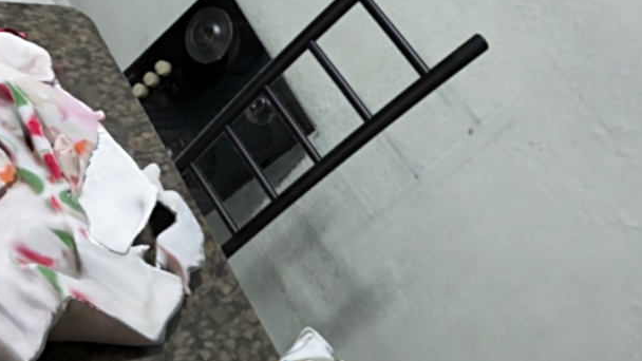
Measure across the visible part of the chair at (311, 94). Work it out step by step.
Actual size ≈ 18.5 cm
Opposite edges: (278, 53), (357, 151)
Apparent size = √((357 − 278)² + (151 − 53)²) = 126 px
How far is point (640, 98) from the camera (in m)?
0.893
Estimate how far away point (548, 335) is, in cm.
103.5
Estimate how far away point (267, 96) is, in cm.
88.3
